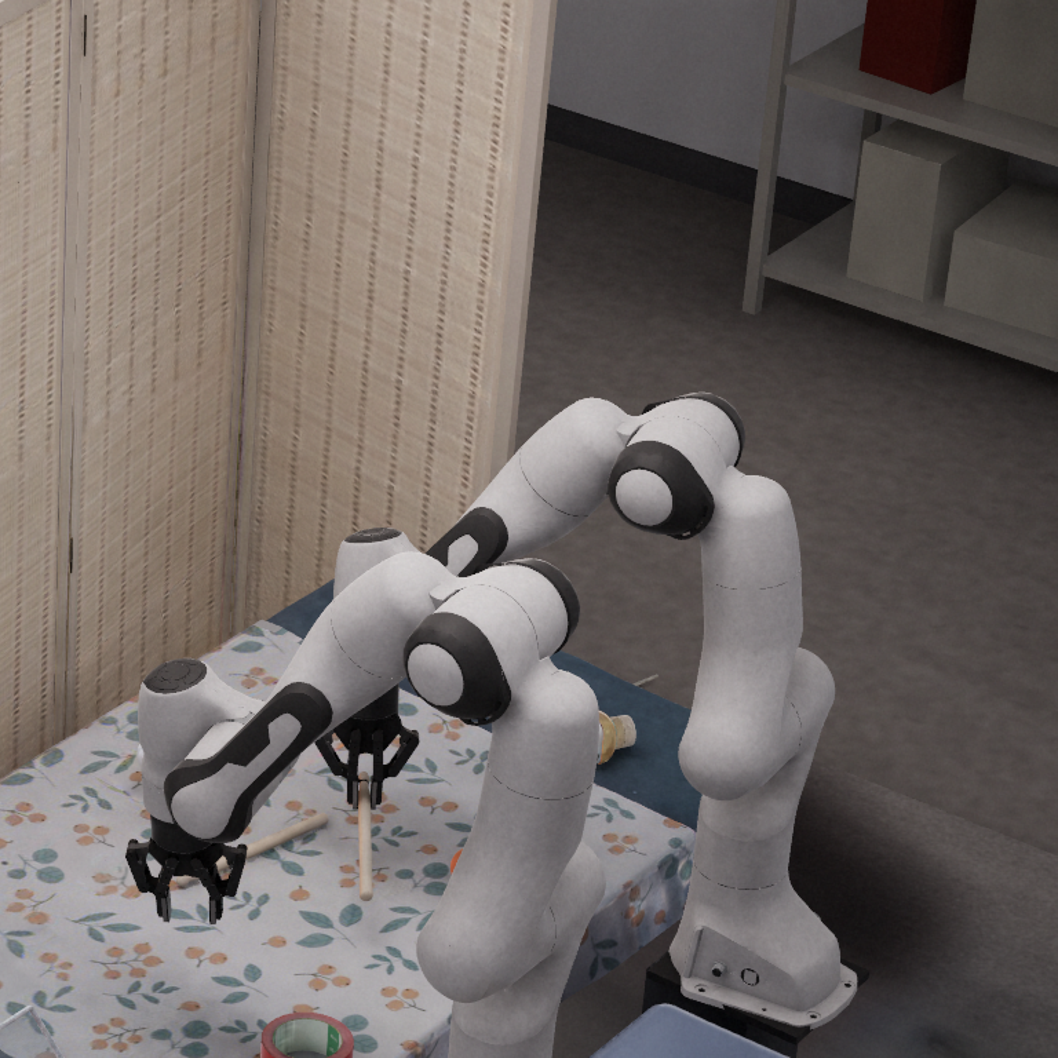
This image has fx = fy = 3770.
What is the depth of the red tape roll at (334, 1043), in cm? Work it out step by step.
Real size ≈ 10.2 cm
Edge pixels: (261, 1035), (352, 1035)
Apparent size = 352 - 261 = 91 px
Distance = focal length * real size / apparent size = 3770 * 10.2 / 91 = 422.6 cm
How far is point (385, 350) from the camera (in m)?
5.164
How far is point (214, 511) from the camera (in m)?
5.435
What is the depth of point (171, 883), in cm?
454.0
